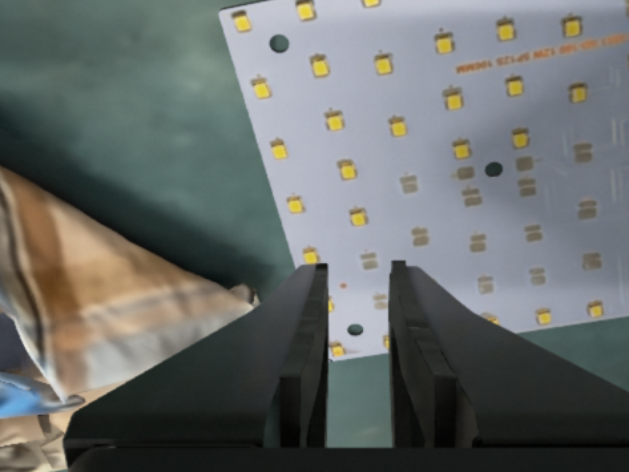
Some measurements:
Please determine whether the spot at pixel 462,404 is closer to the camera than the spot at pixel 289,173. Write 1 for yes and 0 for no.
Answer:
1
which is deeper the spot at pixel 587,273 or the spot at pixel 240,407
Answer:
spot at pixel 587,273
Is the spot at pixel 394,341 nearer the camera than the spot at pixel 49,454, or is it the reverse?
Answer:
spot at pixel 394,341
Please report the distance between the lens and the spot at pixel 369,297. [centimetres] Round it.
Answer:
24
Estimate the real-world distance between the spot at pixel 240,407 and the spot at pixel 289,173. [centimetres] Round it.
Answer:
12
If you stretched a string from the spot at pixel 462,404 straight to the spot at pixel 394,341, how long would it be, in centimetres? Round it.
Answer:
6
